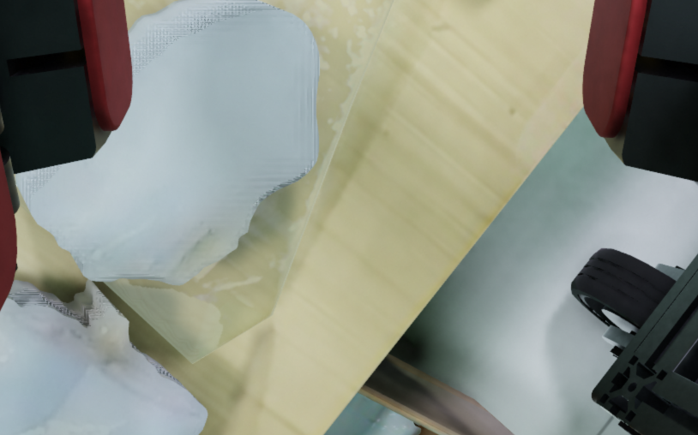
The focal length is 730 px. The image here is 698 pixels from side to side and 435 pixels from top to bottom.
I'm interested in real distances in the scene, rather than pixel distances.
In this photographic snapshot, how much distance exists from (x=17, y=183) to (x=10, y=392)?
0.269 ft

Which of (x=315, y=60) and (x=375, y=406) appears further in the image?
(x=375, y=406)

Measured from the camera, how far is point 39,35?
0.12m

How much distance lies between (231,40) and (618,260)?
44.9 centimetres

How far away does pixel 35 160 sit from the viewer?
131mm

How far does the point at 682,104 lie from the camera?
127 mm

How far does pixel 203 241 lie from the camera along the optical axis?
0.854 feet

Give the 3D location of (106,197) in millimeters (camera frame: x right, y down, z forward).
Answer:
(-82, -7, 247)

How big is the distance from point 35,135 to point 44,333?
0.506 feet

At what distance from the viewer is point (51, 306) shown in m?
0.27

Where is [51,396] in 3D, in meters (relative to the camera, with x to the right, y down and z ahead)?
(-0.109, 0.066, 0.265)

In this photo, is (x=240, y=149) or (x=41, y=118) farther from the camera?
(x=240, y=149)

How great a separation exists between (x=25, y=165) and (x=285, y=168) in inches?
5.12

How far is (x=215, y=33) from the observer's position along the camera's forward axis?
0.24 m

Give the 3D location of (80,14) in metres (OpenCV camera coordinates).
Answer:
(-0.047, -0.035, 0.127)

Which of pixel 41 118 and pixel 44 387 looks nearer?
pixel 41 118

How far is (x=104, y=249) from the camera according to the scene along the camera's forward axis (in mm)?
254

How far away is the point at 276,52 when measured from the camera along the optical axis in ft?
0.80

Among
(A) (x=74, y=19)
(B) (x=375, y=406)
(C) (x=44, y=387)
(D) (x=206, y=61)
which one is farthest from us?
(B) (x=375, y=406)

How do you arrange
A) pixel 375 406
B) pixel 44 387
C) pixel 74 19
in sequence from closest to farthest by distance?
pixel 74 19
pixel 44 387
pixel 375 406

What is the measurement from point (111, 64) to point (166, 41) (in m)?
0.12

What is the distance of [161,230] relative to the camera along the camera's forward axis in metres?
0.25

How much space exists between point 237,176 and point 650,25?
15.7cm
